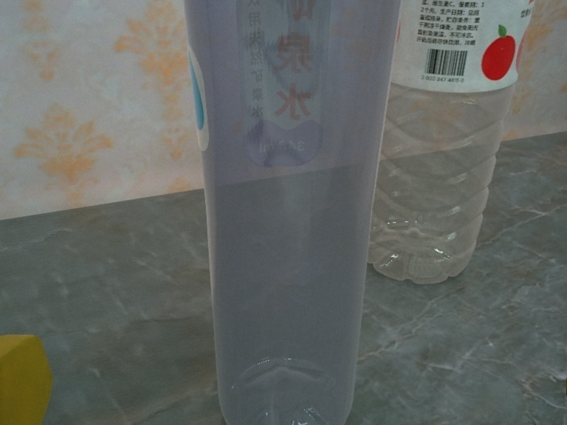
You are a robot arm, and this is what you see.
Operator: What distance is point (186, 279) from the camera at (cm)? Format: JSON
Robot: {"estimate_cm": 29.3}
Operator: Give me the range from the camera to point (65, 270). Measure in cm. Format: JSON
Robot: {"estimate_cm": 29.8}
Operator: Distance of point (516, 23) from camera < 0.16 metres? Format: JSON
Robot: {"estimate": false}
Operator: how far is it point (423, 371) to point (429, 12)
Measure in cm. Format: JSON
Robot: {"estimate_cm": 15.3}
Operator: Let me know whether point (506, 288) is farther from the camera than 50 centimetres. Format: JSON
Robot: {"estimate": false}
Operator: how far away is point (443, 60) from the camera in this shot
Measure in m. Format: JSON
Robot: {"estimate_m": 0.223}
